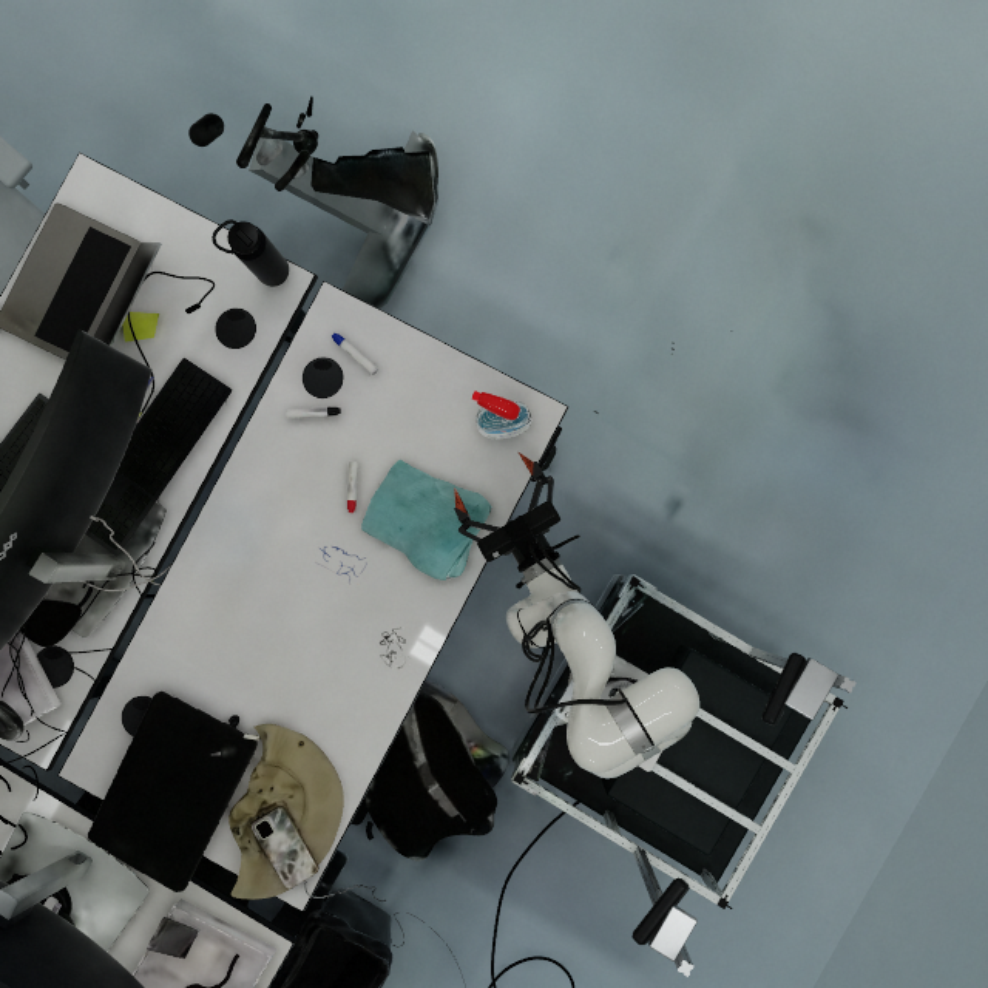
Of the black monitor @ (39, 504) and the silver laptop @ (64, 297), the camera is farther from the silver laptop.
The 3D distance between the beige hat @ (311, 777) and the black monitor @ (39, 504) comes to 2.7 ft.
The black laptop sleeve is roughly 0.8 ft across.
